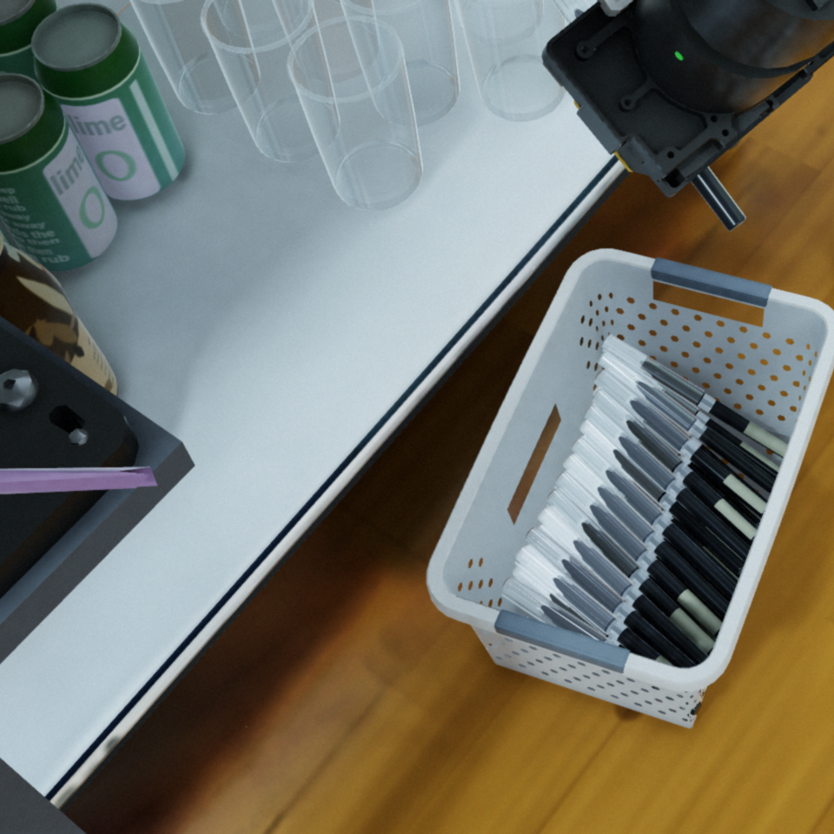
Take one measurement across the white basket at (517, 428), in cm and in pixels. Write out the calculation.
Real size ≈ 25.4 cm
Edges: (553, 683), (704, 268)
Apparent size = sqrt((704 - 553)^2 + (683 - 268)^2) = 442 px
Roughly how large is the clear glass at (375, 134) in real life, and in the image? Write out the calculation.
Real size ≈ 11.2 cm
Edges: (329, 19), (403, 201)
Apparent size = sqrt((403 - 329)^2 + (201 - 19)^2) = 196 px
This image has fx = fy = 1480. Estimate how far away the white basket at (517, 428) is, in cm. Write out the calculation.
Distance = focal length * real size / apparent size = 1480 * 25.4 / 442 = 85.0 cm
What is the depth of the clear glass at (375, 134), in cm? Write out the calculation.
Distance = focal length * real size / apparent size = 1480 * 11.2 / 196 = 84.6 cm
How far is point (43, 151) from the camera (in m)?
0.795
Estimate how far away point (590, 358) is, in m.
0.922
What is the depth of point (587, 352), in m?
0.916
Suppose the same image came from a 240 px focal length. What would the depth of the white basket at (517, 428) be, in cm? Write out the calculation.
Distance = focal length * real size / apparent size = 240 * 25.4 / 442 = 13.8 cm
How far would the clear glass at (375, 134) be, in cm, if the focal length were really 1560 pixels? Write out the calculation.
Distance = focal length * real size / apparent size = 1560 * 11.2 / 196 = 89.1 cm
